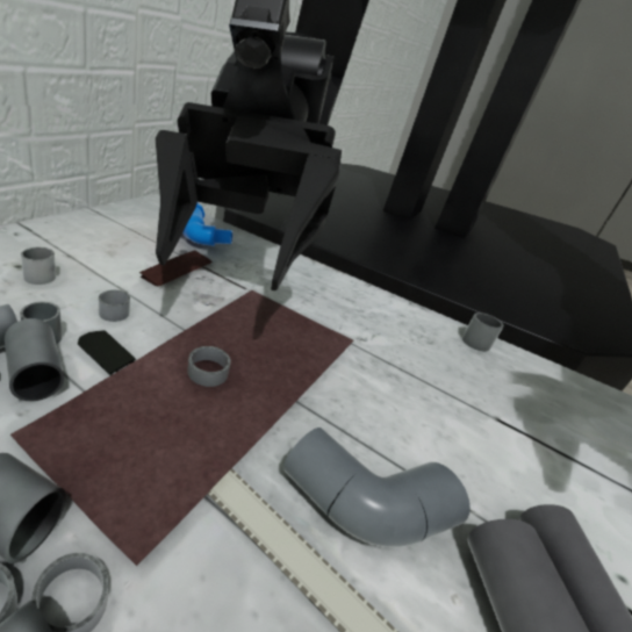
Input: How far away from the viewer does the large brown sheet near (191,438) sit?
Output: 0.226 meters
Input: What's the depth of the grey pipe elbow near (349,494) in this frame?
Output: 0.202 meters
Input: What distance separates the grey pipe elbow near (349,494) from the large brown sheet near (191,438)?
Output: 0.087 meters
Input: depth from camera for the ring near (37,593)
Output: 0.141 meters
Input: How far off is point (465,579) from whoever took this picture?
Output: 0.218 meters
